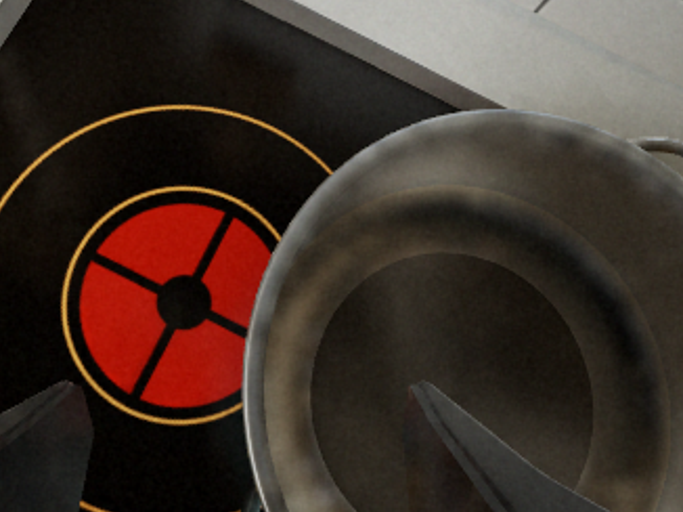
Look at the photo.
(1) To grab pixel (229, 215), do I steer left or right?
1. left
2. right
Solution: 1. left
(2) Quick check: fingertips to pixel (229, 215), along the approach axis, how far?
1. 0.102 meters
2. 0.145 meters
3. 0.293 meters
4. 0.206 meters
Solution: 1. 0.102 meters
